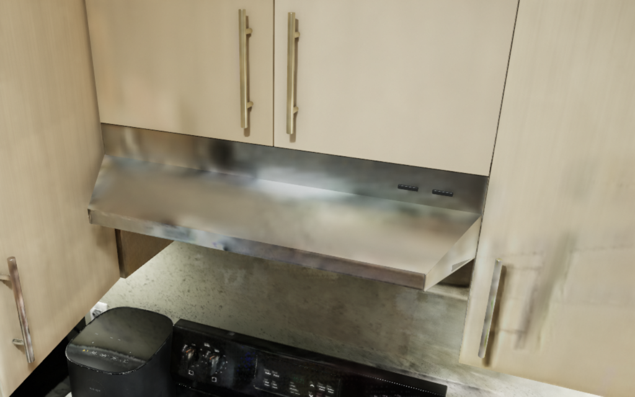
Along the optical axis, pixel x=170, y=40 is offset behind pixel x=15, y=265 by 139 mm.
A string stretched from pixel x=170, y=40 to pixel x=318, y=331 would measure 871 mm.
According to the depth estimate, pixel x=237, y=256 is 1506 mm from the camera.
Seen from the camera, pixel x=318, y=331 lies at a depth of 1506 mm.
